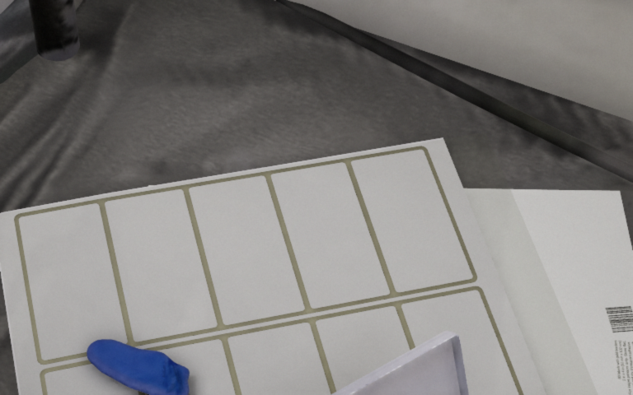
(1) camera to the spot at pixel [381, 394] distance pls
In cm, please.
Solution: 65.2cm
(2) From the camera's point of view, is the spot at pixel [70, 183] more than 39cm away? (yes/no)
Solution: yes
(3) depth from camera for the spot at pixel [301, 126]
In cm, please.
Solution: 87.4cm
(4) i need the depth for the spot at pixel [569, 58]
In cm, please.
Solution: 87.7cm
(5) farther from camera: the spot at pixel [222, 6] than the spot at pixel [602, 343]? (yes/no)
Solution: yes
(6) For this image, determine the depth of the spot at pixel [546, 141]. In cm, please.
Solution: 88.1cm
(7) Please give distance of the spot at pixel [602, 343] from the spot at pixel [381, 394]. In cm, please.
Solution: 19.2cm
